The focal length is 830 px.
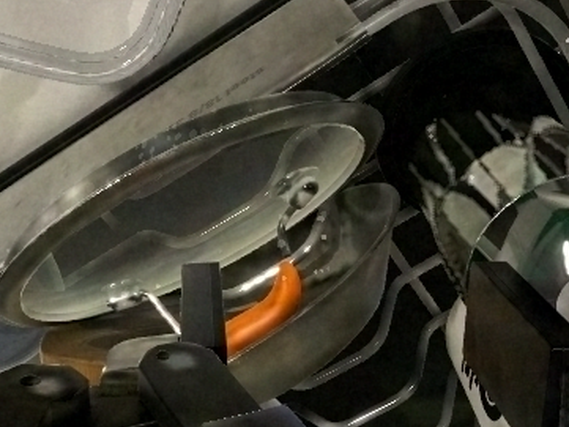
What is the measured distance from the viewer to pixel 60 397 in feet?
0.35

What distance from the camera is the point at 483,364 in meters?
0.16

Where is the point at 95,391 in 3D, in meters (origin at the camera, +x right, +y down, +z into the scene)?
(-0.027, 0.026, 0.120)

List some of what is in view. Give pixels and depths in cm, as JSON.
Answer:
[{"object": "round glass kitchenware", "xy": [303, 155], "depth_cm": 26.4}]

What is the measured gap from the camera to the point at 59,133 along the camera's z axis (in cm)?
39.4

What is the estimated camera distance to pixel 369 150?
12.16 inches

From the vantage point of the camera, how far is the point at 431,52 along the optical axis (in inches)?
12.93

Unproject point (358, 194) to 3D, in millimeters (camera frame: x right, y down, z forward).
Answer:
(31, -8, 350)

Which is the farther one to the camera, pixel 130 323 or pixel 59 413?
pixel 130 323

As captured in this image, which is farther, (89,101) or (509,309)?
(89,101)

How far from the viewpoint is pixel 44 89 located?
382 mm

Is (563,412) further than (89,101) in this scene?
No

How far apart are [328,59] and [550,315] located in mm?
132

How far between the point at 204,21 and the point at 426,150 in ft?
0.42

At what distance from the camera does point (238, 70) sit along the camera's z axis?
287mm

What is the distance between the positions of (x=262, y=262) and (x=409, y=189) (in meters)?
0.07

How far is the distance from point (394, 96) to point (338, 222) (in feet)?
0.20

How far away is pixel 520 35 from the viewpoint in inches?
11.80
